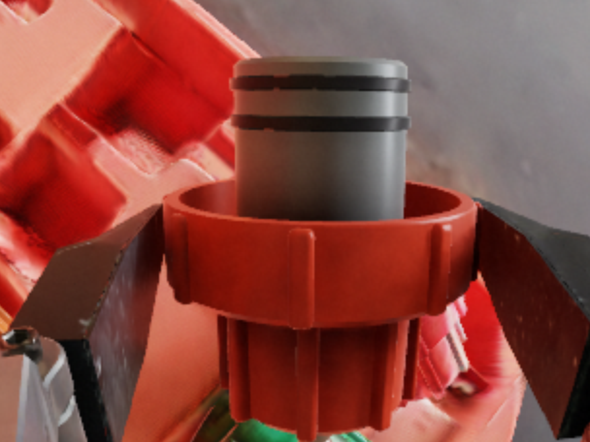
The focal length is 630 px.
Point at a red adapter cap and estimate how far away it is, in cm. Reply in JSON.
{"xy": [278, 254], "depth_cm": 9.6}
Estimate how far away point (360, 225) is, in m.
0.095
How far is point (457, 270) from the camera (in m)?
0.107
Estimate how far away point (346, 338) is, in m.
0.112
